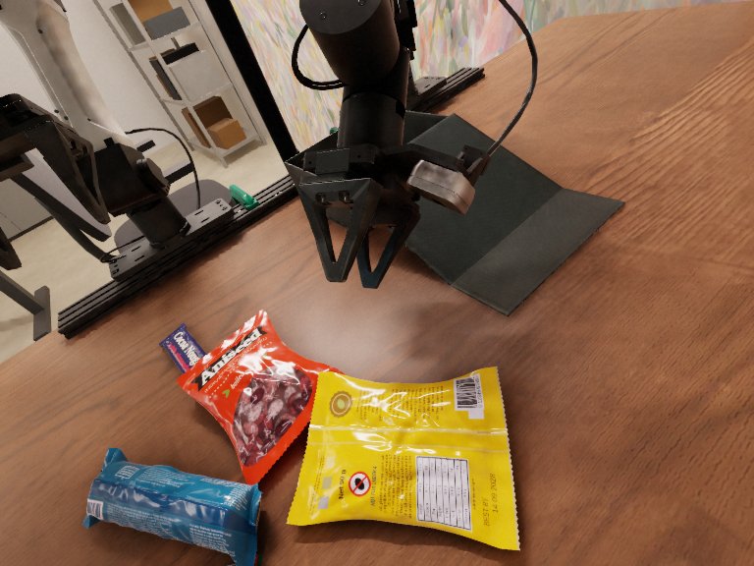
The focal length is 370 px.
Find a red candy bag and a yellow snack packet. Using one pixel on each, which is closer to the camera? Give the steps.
Red candy bag: pixel (257, 364), depth ≈ 36.6 cm
Yellow snack packet: pixel (412, 477), depth ≈ 25.6 cm
Comparison: 25.6 < 36.6
Closer to the camera: yellow snack packet
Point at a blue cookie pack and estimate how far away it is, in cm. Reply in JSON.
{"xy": [177, 511], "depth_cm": 27.2}
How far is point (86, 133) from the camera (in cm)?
47.7
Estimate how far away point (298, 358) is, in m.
0.369
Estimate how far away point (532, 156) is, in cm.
53.3
